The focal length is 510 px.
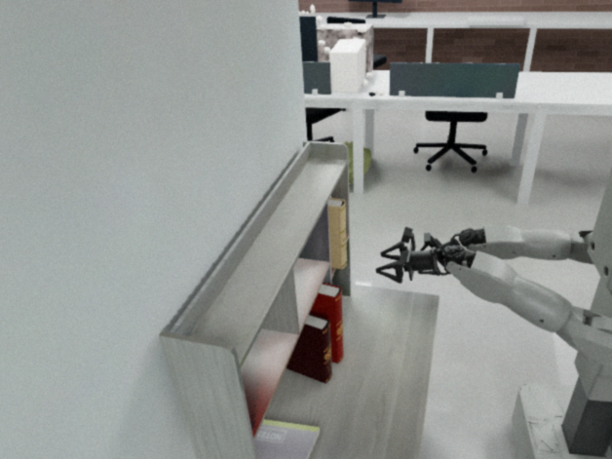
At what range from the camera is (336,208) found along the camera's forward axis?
1462 millimetres

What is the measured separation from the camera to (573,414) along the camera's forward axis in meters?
1.759

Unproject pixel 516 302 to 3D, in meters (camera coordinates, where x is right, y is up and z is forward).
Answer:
(0.563, -0.195, 1.337)

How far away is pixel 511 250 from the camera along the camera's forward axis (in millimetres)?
1718

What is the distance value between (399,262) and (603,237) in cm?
56.7

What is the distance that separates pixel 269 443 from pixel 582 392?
108.0cm

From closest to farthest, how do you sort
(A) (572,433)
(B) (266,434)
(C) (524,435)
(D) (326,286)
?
1. (B) (266,434)
2. (D) (326,286)
3. (A) (572,433)
4. (C) (524,435)

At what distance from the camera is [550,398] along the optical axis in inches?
78.00

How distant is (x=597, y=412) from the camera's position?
1.651 metres

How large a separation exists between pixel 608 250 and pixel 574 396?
679 millimetres

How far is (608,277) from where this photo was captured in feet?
4.404

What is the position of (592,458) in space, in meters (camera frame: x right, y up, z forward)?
(1.014, -0.808, 1.762)

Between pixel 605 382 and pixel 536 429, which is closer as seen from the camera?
pixel 605 382

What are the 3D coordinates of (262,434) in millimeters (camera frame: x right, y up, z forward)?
(-119, -568, 1400)

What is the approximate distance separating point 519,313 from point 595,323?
18.9 centimetres

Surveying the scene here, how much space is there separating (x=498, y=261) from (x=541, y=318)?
182mm

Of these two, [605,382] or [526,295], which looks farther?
[605,382]

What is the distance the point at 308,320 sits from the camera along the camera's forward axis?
1.480 meters

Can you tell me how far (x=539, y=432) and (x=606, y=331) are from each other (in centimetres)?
76.7

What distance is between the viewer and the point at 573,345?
1.314m

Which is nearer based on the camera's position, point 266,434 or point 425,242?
point 266,434

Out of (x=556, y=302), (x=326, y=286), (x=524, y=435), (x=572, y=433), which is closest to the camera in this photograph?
(x=556, y=302)

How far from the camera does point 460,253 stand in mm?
1383
